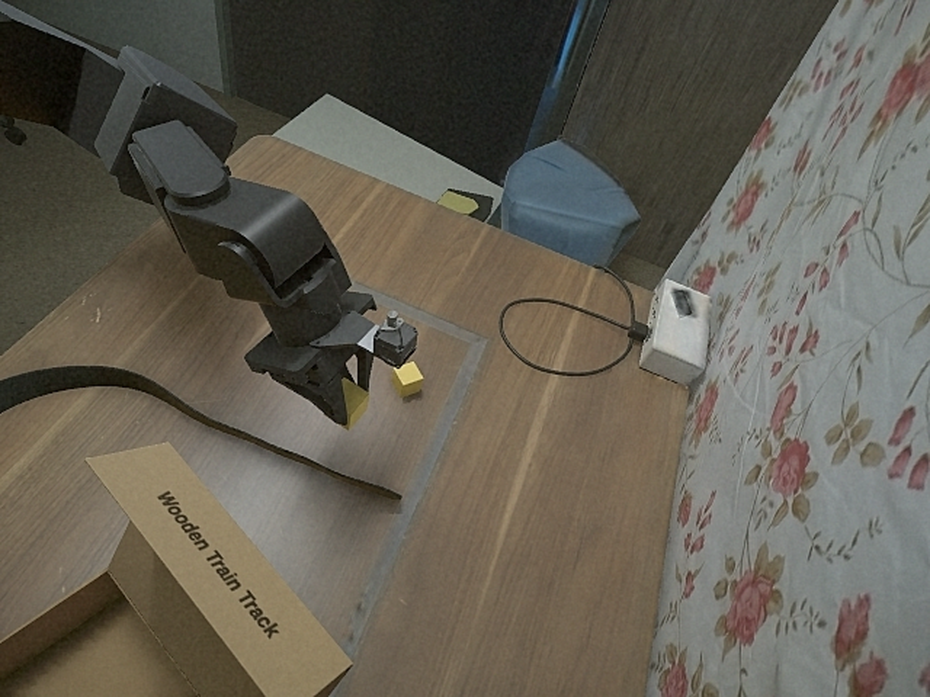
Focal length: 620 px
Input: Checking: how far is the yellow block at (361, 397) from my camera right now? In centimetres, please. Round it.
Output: 57cm.
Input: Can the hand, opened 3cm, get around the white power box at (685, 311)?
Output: No.
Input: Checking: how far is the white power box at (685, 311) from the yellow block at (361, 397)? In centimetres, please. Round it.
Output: 48cm.
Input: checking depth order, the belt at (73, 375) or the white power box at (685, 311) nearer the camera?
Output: The belt.
